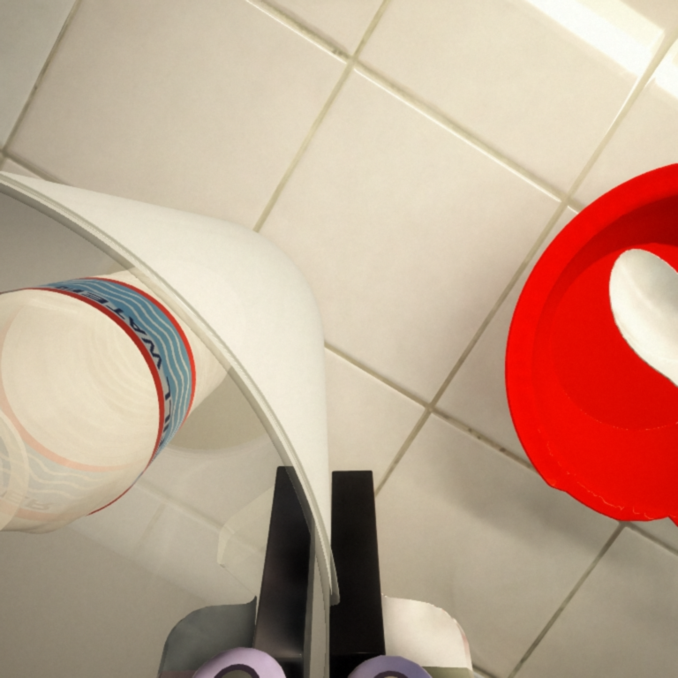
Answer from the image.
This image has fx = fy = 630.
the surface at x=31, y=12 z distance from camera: 26.6 cm
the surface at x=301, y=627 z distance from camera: 8.4 cm
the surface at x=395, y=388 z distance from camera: 29.5 cm
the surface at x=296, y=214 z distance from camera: 28.1 cm
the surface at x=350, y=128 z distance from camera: 27.4 cm
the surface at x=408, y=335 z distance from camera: 29.0 cm
